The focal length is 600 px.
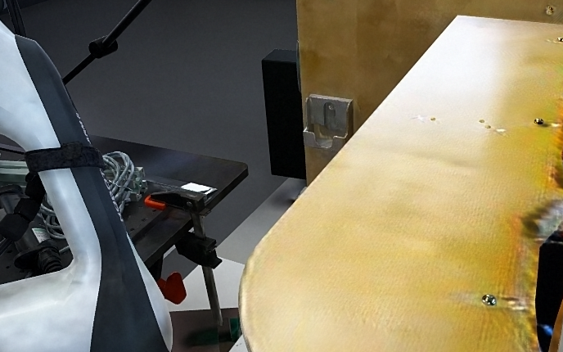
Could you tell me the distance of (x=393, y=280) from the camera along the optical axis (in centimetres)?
32.5

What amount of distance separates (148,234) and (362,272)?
58.9cm

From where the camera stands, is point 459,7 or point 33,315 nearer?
point 33,315

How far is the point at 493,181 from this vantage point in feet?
1.328

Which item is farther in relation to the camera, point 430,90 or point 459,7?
point 459,7

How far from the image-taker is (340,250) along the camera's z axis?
35.1 cm

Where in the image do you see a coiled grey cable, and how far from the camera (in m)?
[117, 180], 0.897 m

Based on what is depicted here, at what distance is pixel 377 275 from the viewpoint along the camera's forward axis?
32.9cm

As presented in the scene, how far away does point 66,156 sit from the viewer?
0.403 metres

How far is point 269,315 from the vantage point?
0.309m

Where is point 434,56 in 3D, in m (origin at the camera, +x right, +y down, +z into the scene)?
(0.161, -0.126, 0.625)

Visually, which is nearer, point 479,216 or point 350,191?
point 479,216

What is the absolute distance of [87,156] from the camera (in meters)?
0.410

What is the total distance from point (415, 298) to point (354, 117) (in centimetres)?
59.9

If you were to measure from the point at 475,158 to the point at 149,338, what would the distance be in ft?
0.855

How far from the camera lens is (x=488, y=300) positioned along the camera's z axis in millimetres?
301

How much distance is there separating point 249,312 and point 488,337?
0.120 m

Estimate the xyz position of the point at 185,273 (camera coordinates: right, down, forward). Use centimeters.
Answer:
(-29.8, 30.3, 190.2)
